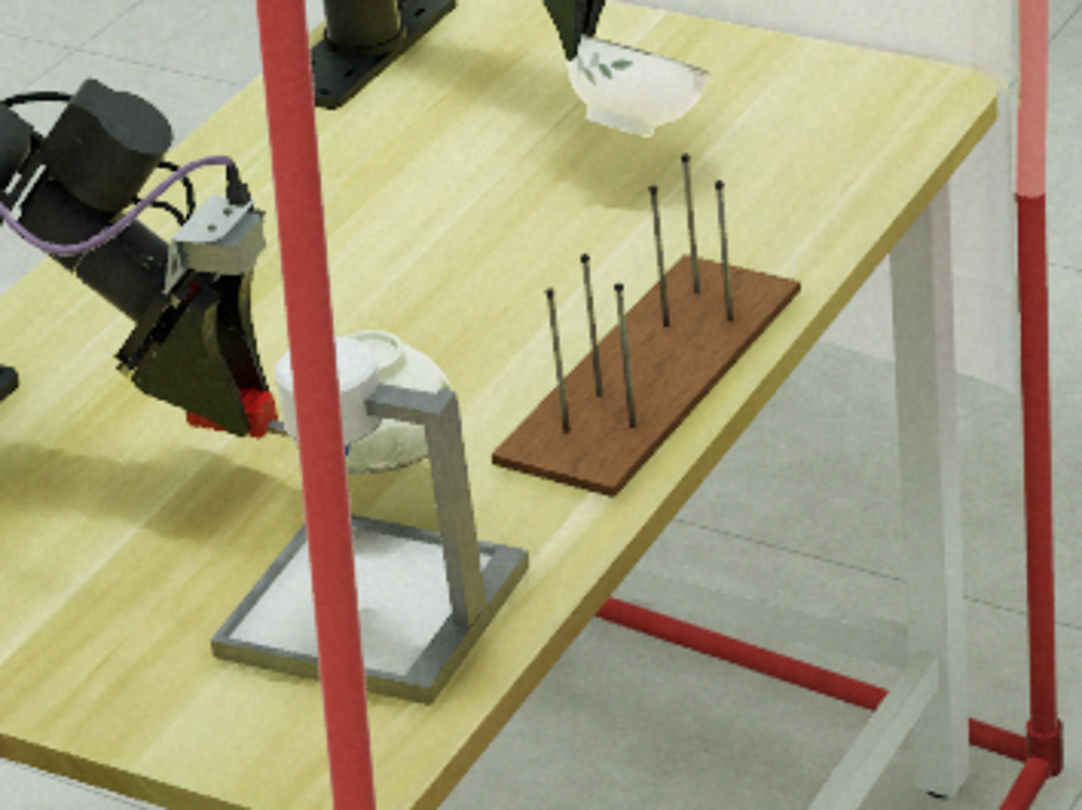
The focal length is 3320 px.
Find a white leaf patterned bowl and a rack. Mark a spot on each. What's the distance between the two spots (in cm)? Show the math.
White leaf patterned bowl: pixel (621, 93), depth ~ 252.5 cm
Rack: pixel (719, 310), depth ~ 244.1 cm
Difference across the image ~ 18.3 cm
Depth difference = 252.5 - 244.1 = 8.4 cm
Distance = sqrt(difference across the image**2 + depth difference**2) = sqrt(18.3**2 + 8.4**2) = 20.1 cm
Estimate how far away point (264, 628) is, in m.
2.174
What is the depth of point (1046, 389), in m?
2.865
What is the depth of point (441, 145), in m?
2.688
